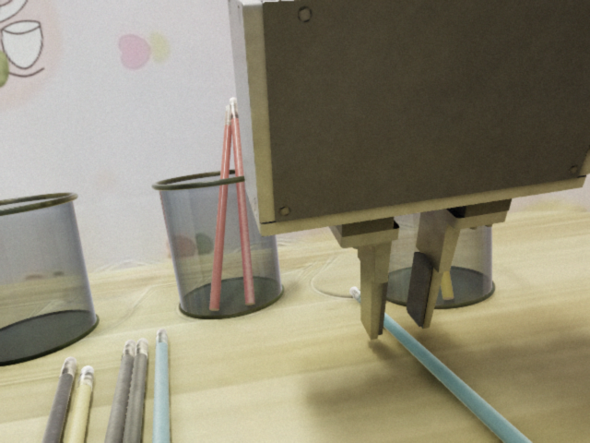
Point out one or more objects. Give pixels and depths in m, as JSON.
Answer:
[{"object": "light blue pencil", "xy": [489, 413], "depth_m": 0.172}, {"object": "yellow pencil", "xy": [76, 417], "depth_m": 0.200}, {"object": "black pencil", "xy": [142, 356], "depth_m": 0.252}]

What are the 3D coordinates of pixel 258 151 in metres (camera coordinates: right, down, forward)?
(-0.013, -0.024, 0.152)

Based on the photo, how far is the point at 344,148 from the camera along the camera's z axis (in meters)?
0.16

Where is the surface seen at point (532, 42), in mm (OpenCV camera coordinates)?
(85, -64, 156)

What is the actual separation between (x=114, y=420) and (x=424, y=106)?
187 mm

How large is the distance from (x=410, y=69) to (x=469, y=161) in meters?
0.05

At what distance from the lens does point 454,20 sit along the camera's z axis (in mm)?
145

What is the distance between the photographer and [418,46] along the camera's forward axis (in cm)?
14.7

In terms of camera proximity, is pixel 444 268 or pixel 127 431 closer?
pixel 127 431

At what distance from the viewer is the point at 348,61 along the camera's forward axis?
0.14m

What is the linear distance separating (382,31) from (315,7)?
0.02 metres

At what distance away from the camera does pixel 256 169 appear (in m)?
0.15

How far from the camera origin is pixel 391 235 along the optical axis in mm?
190

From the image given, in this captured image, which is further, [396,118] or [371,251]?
[371,251]

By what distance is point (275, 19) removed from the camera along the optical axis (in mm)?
132

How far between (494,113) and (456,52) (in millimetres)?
32

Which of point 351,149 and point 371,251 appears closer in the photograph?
point 351,149

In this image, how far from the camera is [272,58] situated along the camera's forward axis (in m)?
0.14
